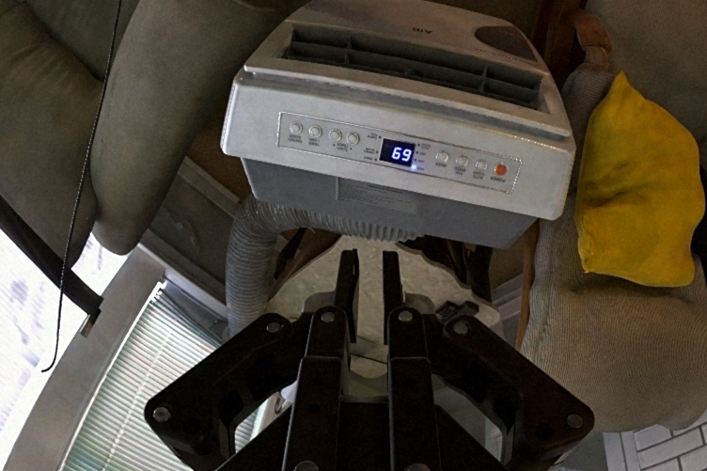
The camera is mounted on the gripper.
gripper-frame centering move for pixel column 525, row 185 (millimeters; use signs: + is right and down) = [192, 93]
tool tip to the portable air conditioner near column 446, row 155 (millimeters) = 307
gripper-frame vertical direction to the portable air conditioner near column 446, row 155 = down
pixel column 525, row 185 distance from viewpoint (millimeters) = 457
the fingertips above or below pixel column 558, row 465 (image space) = above
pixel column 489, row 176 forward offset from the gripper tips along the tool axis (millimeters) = 285
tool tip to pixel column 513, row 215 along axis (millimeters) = 307
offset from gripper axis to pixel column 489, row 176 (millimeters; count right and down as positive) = [143, 82]
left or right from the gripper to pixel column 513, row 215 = right
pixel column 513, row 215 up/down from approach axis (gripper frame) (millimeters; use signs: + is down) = 154
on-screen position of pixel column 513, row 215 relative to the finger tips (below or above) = above
